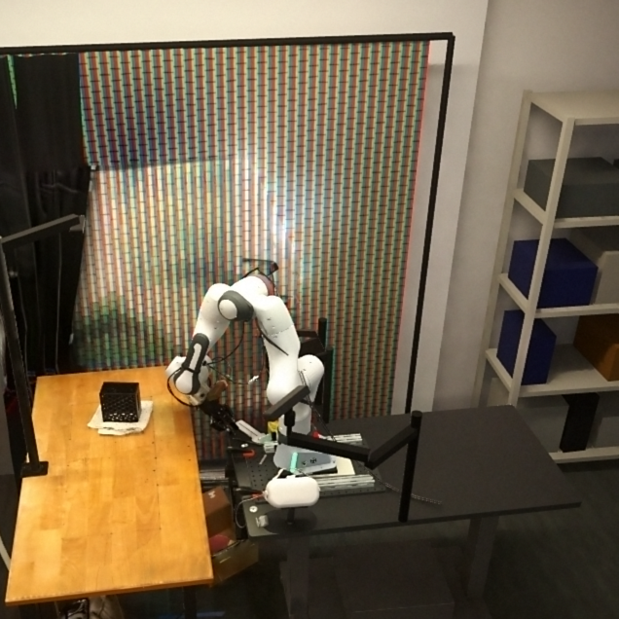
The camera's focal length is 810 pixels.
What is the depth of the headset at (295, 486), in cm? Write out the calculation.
True span ~ 16.5 cm
Opposite edges: (265, 489), (318, 485)
Span in pixels = sqrt((318 - 265)**2 + (489 - 485)**2) = 53 px
Distance = focal length * true span / span in pixels = 810 * 16.5 / 53 = 252.2 cm
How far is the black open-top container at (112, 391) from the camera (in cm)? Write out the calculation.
True span ~ 15.0 cm
Opposite edges: (100, 402), (141, 402)
Span in pixels = 141 - 100 = 41 px
Distance = focal length * true span / span in pixels = 810 * 15.0 / 41 = 296.3 cm
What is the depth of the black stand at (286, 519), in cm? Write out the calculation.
True span ~ 15.9 cm
Opposite edges: (268, 521), (316, 518)
Span in pixels = sqrt((316 - 268)**2 + (521 - 518)**2) = 48 px
Distance = focal length * true span / span in pixels = 810 * 15.9 / 48 = 268.3 cm
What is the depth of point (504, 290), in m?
3.97
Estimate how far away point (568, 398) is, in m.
3.96
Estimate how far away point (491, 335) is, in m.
4.11
